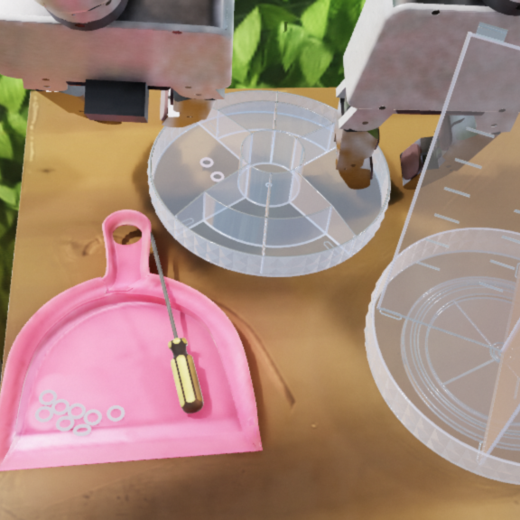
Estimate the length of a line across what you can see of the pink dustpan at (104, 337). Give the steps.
Actual size: about 16.8 cm
Endpoints: (12, 345), (234, 326)
Apparent size = sqrt((234 - 12)^2 + (345 - 326)^2) = 223 px
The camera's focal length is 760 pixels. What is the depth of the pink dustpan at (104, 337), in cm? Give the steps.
Depth = focal length * actual size / apparent size = 760 * 16.8 / 223 = 57.3 cm
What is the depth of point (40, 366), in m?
0.59
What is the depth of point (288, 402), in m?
0.59
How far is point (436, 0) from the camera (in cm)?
46.4
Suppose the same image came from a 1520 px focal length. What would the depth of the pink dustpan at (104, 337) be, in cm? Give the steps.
Depth = focal length * actual size / apparent size = 1520 * 16.8 / 223 = 114.5 cm
